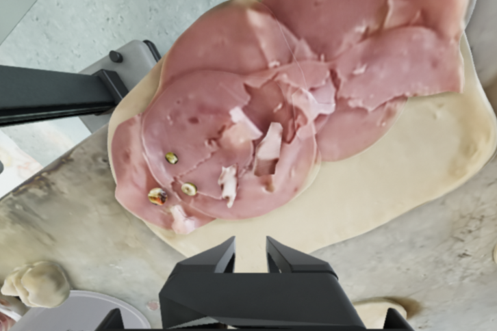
left or right to line up w/ the ham strip at (269, 159)?
right
how far do I still have to push forward to be even with the spot at (228, 101)
Report lengths in metres.
0.020
Is the spot at (181, 239) on the gripper's line, within 0.035 metres? (Y/N)
N
In the image, to point at the large dough sheet at (433, 163), up or down for the end effector?
up
wrist camera: gripper needs up or down to point at the spot at (228, 101)?
up
